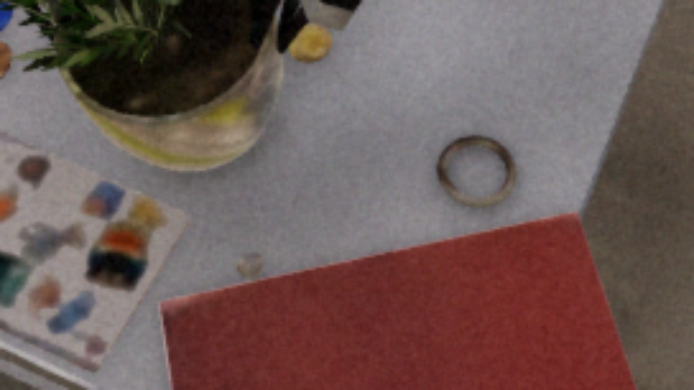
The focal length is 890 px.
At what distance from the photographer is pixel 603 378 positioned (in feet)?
2.441

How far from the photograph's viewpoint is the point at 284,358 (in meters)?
0.760

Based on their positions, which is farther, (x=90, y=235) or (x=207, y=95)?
(x=90, y=235)

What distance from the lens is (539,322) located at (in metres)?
0.764

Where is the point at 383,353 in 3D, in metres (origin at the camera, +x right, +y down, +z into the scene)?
(0.032, 0.132, 0.759)

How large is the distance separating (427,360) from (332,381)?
0.263 feet

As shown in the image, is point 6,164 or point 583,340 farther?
point 6,164

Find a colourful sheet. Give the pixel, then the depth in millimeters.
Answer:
(70, 294), 800 millimeters

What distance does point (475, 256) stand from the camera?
0.789 metres

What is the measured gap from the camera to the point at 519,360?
75.2 cm

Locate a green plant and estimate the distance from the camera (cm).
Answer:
[192, 100], 72.1 cm

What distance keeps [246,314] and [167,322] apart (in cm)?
6.7

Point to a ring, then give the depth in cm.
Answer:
[445,161], 82.8 cm

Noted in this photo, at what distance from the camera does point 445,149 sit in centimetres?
83.5

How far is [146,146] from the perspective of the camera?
737 millimetres

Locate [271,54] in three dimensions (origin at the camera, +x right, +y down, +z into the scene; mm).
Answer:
(-62, -116, 732)

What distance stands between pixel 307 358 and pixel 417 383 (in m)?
0.094

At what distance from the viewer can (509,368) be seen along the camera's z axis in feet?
2.461

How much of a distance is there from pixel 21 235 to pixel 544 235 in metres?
0.470

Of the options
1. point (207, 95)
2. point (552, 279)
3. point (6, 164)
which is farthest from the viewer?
point (6, 164)
